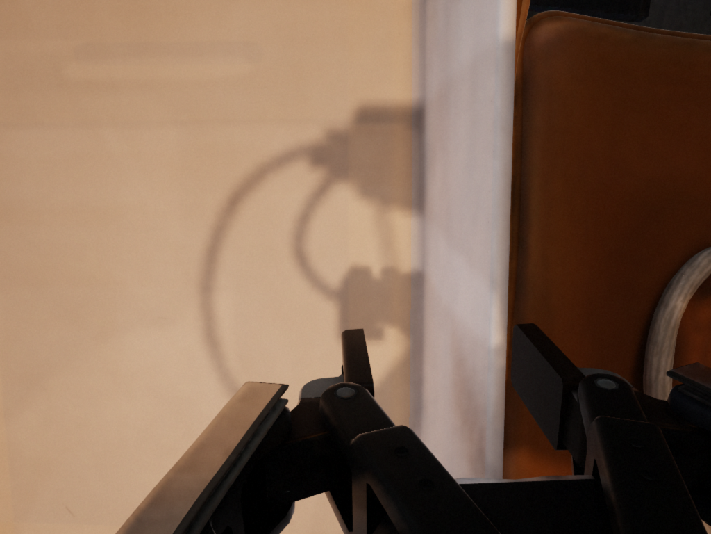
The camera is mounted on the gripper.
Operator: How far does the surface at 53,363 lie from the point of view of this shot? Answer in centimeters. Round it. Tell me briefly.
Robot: Measured from the camera, the surface at 53,363 is 30 centimeters away.
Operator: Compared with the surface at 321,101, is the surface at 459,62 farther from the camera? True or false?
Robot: False.
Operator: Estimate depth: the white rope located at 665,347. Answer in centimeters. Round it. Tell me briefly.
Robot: The range from the camera to the white rope located at 665,347 is 29 centimeters.
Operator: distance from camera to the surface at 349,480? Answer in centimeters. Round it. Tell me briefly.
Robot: The surface at 349,480 has a depth from the camera of 12 centimeters.
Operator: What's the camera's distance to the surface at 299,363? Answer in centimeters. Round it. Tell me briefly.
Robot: Seen from the camera, the surface at 299,363 lies at a depth of 29 centimeters.
